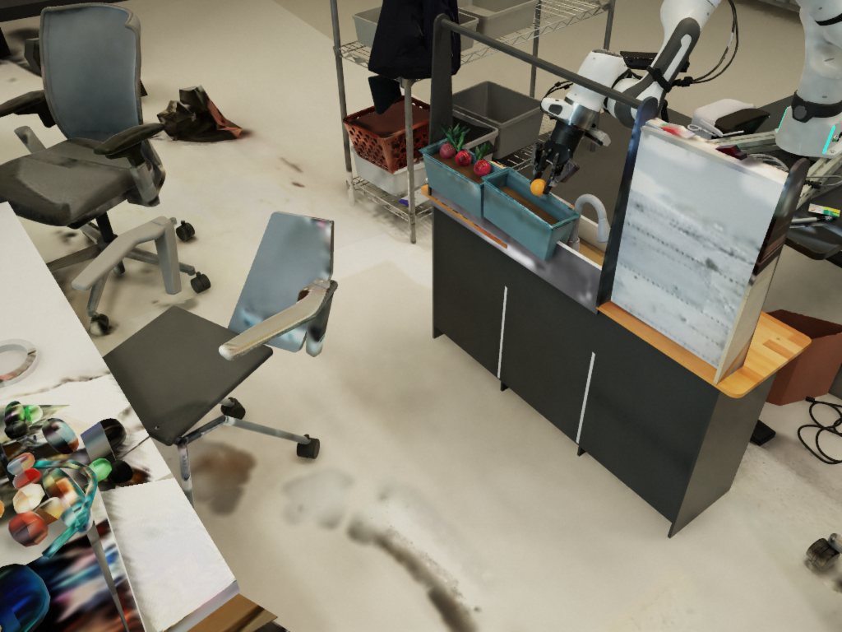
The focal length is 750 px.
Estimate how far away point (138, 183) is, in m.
2.50
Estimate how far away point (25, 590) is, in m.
1.15
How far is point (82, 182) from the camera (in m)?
2.49
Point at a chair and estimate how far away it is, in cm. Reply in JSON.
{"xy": [169, 360], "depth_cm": 186.8}
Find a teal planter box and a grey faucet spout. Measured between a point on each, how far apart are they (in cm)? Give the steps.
Teal planter box: pixel (553, 224), depth ≈ 187.8 cm
Grey faucet spout: pixel (578, 206), depth ≈ 184.1 cm
Gap in the image plane ≈ 6.7 cm
Depth gap = 187.8 - 184.1 = 3.7 cm
Straight-line distance = √(gap in the image plane² + depth gap²) = √(6.7² + 3.7²) = 7.7 cm
